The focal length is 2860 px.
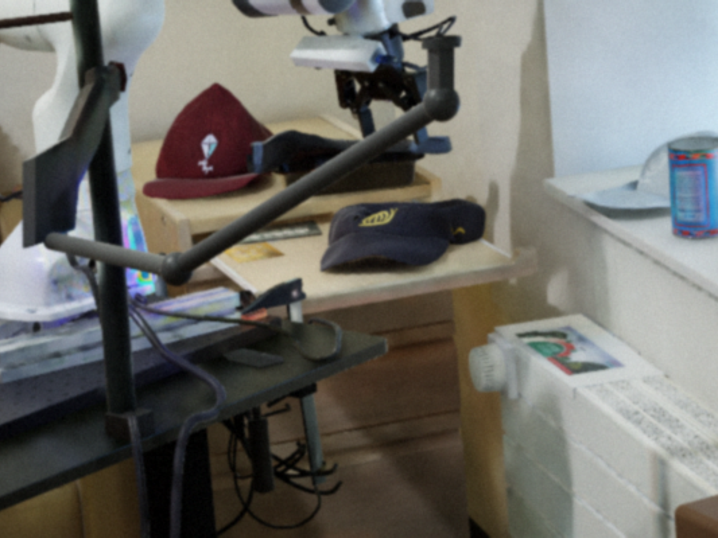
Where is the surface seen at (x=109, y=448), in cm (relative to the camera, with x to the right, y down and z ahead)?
(-26.4, 19.1, 303.4)

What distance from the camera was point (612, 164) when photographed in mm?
3919

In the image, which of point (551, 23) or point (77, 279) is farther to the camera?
point (551, 23)

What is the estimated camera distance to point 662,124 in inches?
154.53

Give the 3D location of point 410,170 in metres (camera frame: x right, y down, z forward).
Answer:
(0.073, -0.142, 4.102)

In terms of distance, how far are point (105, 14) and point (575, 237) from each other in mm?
905

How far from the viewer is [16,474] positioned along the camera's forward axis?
297.6cm

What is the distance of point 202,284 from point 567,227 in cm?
53.3

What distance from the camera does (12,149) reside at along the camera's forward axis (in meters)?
4.487

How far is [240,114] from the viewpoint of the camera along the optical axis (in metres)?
4.230

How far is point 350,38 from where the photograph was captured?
370.5 cm

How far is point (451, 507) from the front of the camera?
4.231m

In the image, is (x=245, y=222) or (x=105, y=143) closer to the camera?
(x=245, y=222)

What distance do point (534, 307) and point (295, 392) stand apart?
0.833 metres

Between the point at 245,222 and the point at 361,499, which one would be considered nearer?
the point at 245,222

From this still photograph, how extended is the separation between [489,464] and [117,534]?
740 millimetres

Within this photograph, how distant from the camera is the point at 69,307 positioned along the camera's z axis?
3263mm
